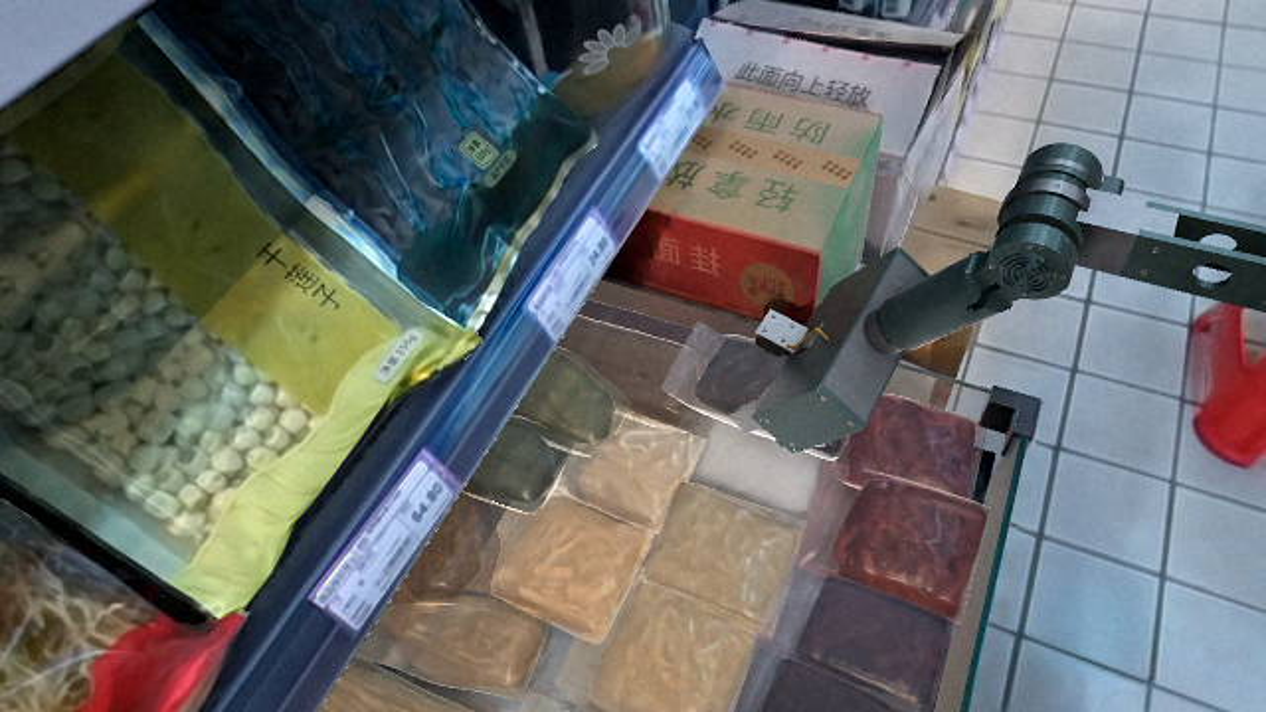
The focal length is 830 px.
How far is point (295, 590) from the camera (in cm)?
41.8
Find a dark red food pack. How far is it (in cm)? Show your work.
Pixel: (901, 552)
Opposite edges: (807, 509), (974, 565)
Span in pixels = √((974 − 807)² + (565 − 509)²) = 176 px
Physical span ≈ 14.8 cm
Depth = focal length × physical span ÷ span in pixels = 830 × 14.8 ÷ 176 = 69.8 cm
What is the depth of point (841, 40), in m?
1.215
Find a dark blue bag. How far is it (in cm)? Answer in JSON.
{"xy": [396, 137], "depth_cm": 46.9}
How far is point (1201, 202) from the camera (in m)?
2.047
